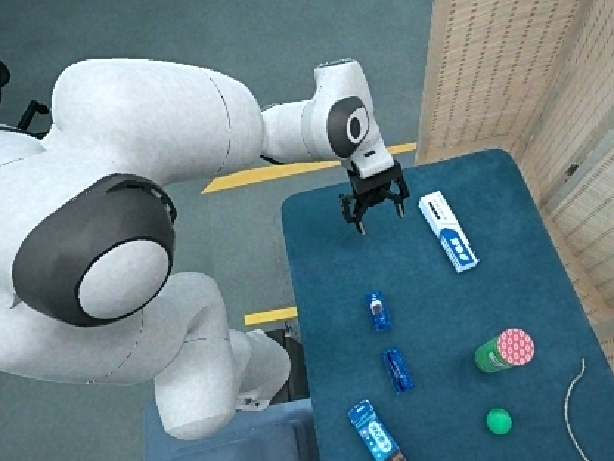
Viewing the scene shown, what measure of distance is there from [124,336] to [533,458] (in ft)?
2.72

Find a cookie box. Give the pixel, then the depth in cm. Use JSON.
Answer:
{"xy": [359, 415], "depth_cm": 77.5}

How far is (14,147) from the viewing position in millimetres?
329

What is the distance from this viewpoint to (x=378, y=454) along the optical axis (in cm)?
73.2

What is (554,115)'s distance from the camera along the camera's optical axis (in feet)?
3.67

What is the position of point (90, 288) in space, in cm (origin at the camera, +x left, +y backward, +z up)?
(14.1, -27.9, -4.1)

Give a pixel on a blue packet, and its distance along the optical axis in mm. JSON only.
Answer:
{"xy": [384, 318], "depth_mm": 862}

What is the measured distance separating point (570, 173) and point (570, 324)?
0.39m

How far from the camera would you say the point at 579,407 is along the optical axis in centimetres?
71.6

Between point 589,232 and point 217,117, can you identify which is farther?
point 589,232

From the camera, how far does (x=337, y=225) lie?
104.3 cm

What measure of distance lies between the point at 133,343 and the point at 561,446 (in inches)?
33.91

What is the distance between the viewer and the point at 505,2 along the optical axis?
91.5 cm

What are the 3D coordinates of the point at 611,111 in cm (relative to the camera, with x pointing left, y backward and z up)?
(-63.7, -68.8, 24.9)

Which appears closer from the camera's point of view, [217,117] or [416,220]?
[217,117]

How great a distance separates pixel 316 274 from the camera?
3.254 ft

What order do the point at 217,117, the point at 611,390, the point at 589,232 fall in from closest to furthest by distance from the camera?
the point at 217,117 < the point at 611,390 < the point at 589,232

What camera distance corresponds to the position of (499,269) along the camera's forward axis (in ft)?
2.92

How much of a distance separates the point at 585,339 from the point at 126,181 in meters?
0.97
